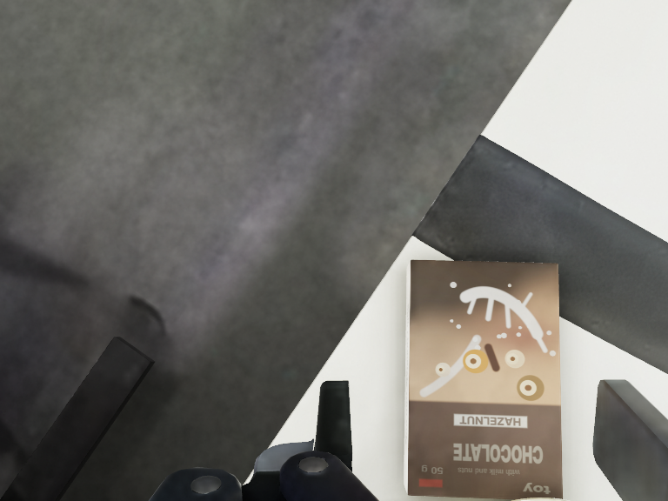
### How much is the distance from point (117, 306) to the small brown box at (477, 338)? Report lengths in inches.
35.4

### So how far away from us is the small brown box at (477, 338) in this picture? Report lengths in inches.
8.7

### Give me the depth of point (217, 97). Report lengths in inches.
42.5

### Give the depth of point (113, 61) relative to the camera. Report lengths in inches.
43.1

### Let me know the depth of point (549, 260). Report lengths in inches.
9.6

